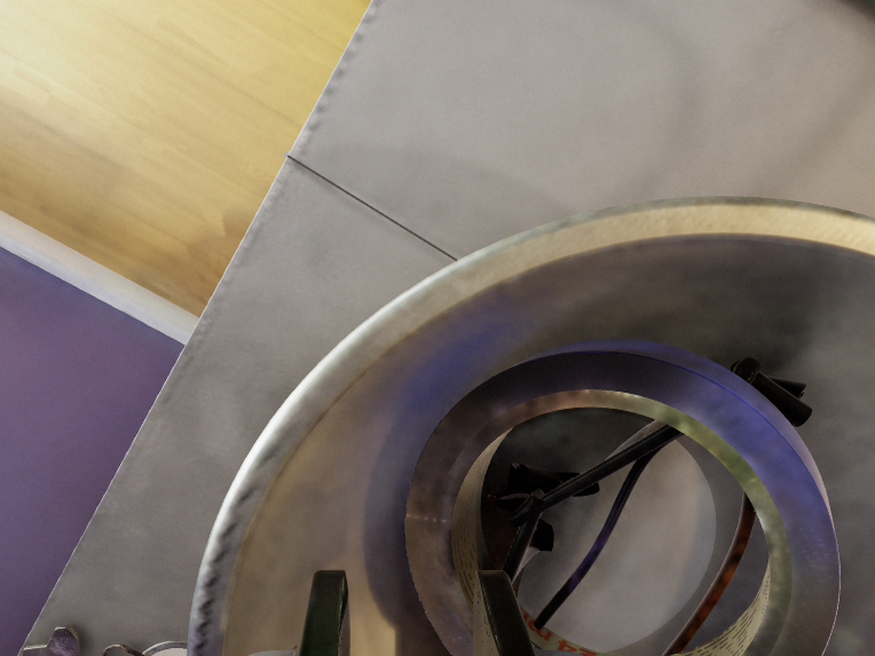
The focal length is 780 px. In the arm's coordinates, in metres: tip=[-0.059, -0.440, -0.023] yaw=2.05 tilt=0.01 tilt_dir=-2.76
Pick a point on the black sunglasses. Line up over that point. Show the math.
Black sunglasses: at (537, 484)
Going straight down, the gripper lands at: (402, 508)
Error right in the image ~ 0.038 m
Error up in the image ~ 0.010 m
Image right, in the arm's axes = (cos(yaw), sin(yaw)) = (cos(2.05), sin(2.05)) = (-0.461, 0.887)
Image up, in the arm's axes = (-sin(yaw), cos(yaw)) = (-0.887, -0.461)
Move = error right * image right + error up * image up = 0.038 * (-0.461, 0.887) + 0.010 * (-0.887, -0.461) = (-0.026, 0.029) m
New position = tip + move = (-0.059, -0.440) + (-0.026, 0.029) = (-0.085, -0.411) m
Distance to move = sqrt((-0.026)**2 + 0.029**2) = 0.039 m
Lined up already (within 0.02 m)? 0.039 >= 0.02, so no
